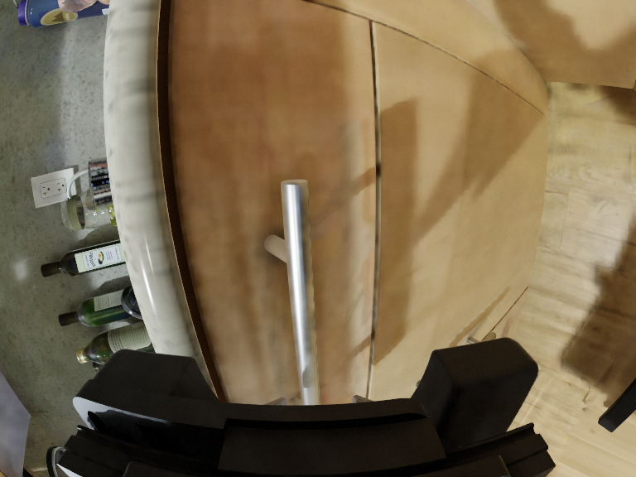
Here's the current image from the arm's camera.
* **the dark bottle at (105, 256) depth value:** 507 mm
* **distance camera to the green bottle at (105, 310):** 514 mm
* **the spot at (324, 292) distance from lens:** 186 mm
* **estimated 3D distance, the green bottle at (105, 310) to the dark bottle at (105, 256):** 124 mm
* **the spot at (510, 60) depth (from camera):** 296 mm
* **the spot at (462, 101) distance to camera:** 234 mm
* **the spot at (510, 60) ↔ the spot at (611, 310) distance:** 706 mm
